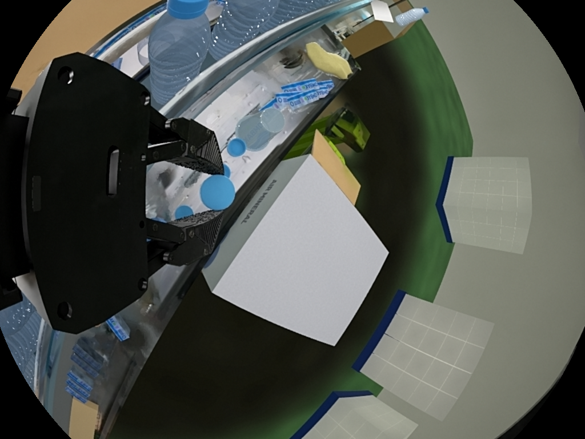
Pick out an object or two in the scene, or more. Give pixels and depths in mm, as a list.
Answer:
- water cup [253,132]: 333 mm
- label [304,86]: 430 mm
- white carton box [309,237]: 346 mm
- bottle [399,19]: 631 mm
- loose blue cap [218,192]: 183 mm

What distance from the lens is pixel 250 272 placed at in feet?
0.974

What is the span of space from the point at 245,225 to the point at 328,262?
159mm

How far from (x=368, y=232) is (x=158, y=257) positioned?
0.400 m

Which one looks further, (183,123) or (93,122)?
(183,123)

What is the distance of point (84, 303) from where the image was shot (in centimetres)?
3.7

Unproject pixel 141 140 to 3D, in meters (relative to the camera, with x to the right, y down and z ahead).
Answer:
(-0.054, -0.028, 0.060)

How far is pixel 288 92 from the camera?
40.9 cm

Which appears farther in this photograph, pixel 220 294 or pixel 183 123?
pixel 220 294

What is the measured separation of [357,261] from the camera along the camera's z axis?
0.417m

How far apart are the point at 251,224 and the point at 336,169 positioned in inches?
8.48

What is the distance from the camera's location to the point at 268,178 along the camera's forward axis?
15.59 inches

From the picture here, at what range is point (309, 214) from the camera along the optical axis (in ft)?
1.119

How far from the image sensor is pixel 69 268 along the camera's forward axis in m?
0.033

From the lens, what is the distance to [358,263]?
420mm

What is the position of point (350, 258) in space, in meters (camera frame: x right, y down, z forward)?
(0.113, 0.075, 0.405)

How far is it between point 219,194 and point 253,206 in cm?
17.0

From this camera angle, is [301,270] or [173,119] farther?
[301,270]
